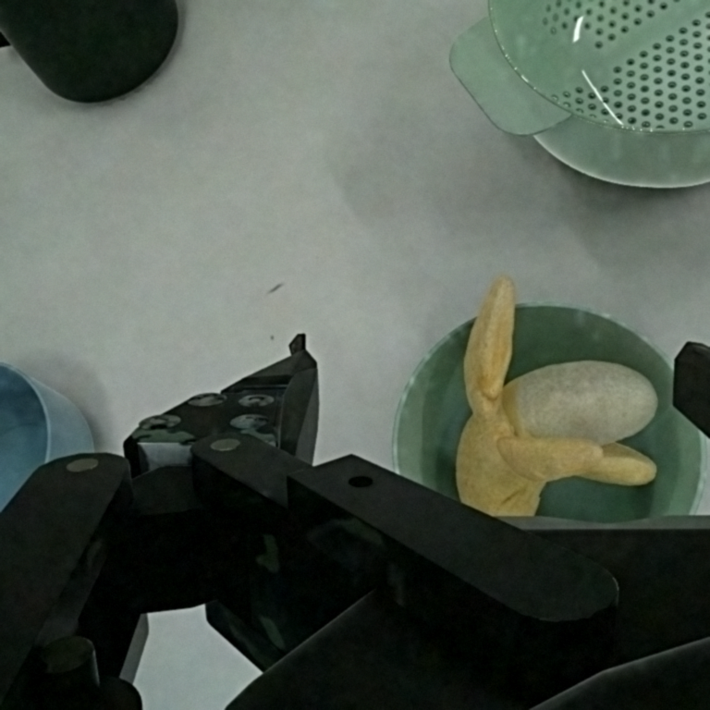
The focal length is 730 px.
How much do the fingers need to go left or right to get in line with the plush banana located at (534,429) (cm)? Right: 3.7 cm.
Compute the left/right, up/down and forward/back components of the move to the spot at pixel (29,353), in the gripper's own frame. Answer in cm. Left: 26.8 cm, down: 7.6 cm, forward: 27.3 cm.
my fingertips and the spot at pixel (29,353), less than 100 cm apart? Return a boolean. True
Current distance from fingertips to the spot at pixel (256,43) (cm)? 41.8 cm.
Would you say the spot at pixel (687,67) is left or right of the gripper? Right.
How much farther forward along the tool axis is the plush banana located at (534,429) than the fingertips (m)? 0.108 m.
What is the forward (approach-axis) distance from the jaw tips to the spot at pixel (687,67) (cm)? 28.7 cm.
